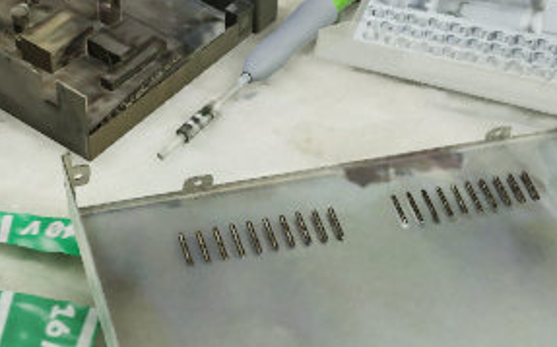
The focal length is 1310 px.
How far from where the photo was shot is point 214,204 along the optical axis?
542 millimetres

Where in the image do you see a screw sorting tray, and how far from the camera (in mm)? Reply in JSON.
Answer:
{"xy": [497, 26], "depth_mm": 651}

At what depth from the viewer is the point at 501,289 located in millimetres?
538

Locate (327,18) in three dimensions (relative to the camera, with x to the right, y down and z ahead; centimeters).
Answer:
(2.5, -7.9, 66.2)

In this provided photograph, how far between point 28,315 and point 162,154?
11.5 cm

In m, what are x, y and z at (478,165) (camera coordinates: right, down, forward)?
(0.089, -0.003, 0.579)

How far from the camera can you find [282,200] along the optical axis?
0.549 m

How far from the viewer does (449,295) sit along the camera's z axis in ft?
1.745

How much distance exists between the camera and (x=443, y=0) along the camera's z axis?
2.217 feet

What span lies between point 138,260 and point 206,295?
3.0 centimetres

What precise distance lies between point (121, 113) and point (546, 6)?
0.227m

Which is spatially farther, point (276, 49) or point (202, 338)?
point (276, 49)

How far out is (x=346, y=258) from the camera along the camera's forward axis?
53.6 cm

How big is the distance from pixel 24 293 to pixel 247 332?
90mm

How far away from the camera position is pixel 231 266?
524 mm

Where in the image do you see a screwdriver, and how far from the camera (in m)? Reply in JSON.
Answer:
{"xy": [309, 20], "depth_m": 0.656}

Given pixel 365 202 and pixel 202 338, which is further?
pixel 365 202

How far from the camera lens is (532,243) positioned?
0.556 meters
